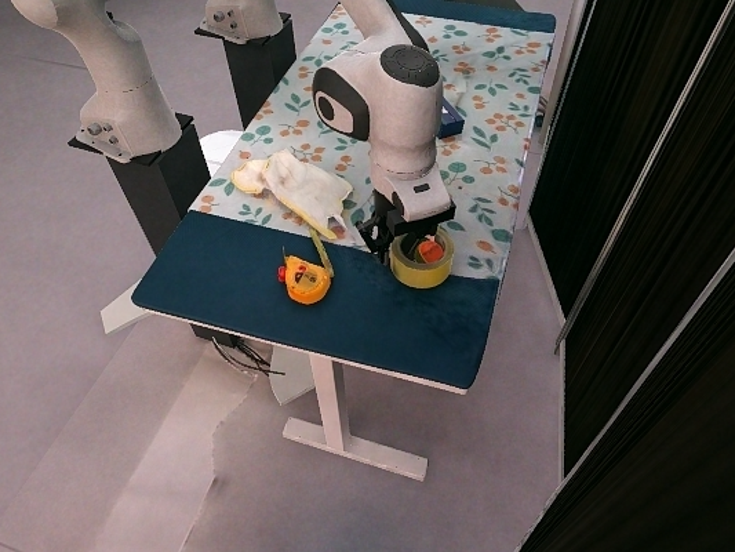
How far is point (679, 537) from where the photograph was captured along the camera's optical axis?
195 millimetres

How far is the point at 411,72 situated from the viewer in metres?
0.596

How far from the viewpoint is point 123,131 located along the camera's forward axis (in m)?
1.058

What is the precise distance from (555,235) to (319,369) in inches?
37.43

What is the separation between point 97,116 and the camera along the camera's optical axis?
1.069m

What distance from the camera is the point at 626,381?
3.267ft

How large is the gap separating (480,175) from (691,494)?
89.5 cm

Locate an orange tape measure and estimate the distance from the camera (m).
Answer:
[312, 282], 0.856 m

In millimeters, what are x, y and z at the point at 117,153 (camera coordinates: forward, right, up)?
(1104, -517, 253)

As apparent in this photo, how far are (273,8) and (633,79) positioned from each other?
0.895 meters

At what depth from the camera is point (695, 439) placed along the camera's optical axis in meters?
0.259

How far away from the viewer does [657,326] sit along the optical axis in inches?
35.24

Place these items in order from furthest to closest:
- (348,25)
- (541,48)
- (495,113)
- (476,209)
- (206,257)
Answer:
(348,25), (541,48), (495,113), (476,209), (206,257)

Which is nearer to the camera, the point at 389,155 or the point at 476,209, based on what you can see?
the point at 389,155

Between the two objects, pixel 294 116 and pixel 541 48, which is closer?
pixel 294 116

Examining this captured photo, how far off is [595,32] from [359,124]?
3.273 ft

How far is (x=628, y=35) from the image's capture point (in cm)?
118.9

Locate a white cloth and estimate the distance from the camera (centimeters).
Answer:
[317, 189], 101.3 centimeters

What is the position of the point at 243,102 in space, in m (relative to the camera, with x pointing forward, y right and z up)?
(1.570, -0.366, 0.509)
